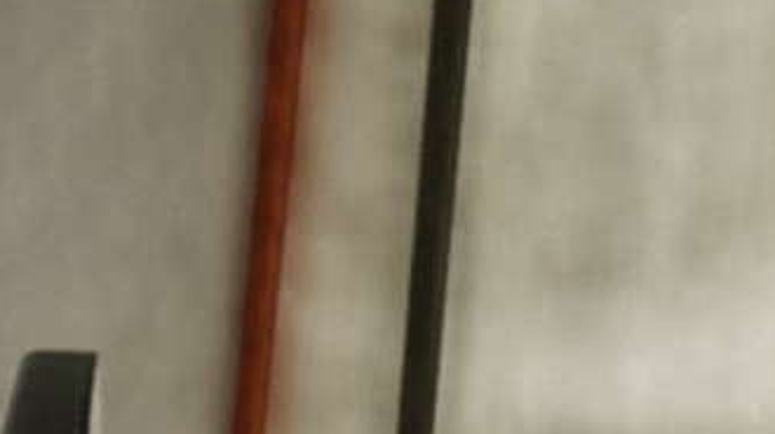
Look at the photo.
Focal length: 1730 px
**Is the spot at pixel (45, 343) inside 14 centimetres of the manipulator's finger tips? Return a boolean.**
true

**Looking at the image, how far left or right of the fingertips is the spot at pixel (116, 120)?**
left by 4.5 centimetres

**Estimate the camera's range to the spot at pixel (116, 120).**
about 20.7 centimetres

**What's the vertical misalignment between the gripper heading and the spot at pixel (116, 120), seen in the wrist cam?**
up by 1.4 centimetres

